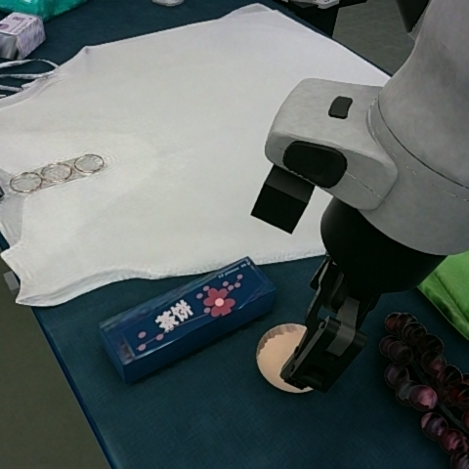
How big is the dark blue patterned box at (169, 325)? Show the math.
Real size ≈ 16.0 cm
Edges: (108, 356), (266, 277)
Size in the image = sqrt((266 - 108)^2 + (356 - 277)^2) = 177 px
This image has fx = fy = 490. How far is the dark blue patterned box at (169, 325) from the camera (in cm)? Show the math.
Depth = focal length * real size / size in the image = 490 * 16.0 / 177 = 44.3 cm
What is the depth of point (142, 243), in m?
0.534
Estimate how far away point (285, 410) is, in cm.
42.4
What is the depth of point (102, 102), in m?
0.716
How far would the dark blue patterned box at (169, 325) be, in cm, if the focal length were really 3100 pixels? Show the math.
Depth = focal length * real size / size in the image = 3100 * 16.0 / 177 = 280.2 cm
